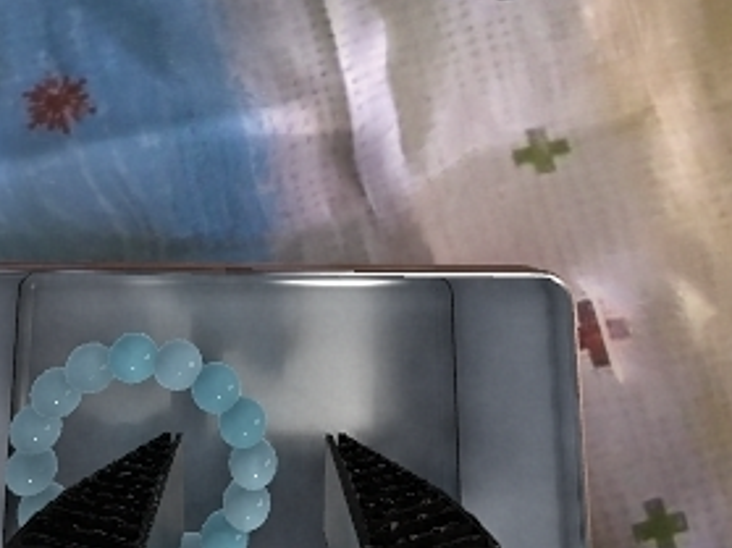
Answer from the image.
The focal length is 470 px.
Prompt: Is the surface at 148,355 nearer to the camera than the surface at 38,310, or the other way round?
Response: surface at 148,355

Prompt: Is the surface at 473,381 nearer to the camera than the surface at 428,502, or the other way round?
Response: surface at 428,502

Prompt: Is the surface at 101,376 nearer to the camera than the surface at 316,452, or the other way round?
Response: surface at 101,376

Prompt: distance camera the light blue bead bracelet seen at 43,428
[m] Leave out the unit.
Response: 0.106

